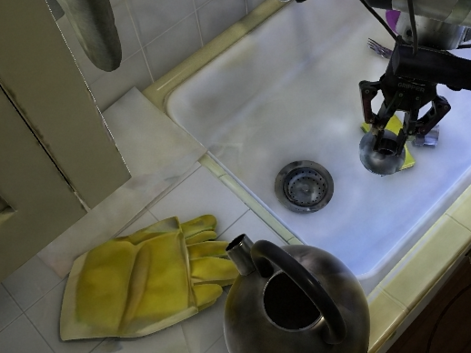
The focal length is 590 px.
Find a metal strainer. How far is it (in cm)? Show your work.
Location: (306, 192)
Opposite edges: (284, 186), (325, 186)
Size in pixels = 325 − 284 = 41 px
Real size ≈ 7.8 cm
Depth = focal length × real size ÷ size in pixels = 590 × 7.8 ÷ 41 = 112.2 cm
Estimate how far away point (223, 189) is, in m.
0.93
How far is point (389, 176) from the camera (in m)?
1.14
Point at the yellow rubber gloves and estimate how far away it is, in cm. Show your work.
Location: (127, 280)
Opposite edges: (124, 236), (159, 330)
Size in pixels = √((159 − 124)² + (330 − 236)²) = 100 px
Real size ≈ 13.8 cm
Depth = focal length × real size ÷ size in pixels = 590 × 13.8 ÷ 100 = 81.4 cm
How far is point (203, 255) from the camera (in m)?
0.83
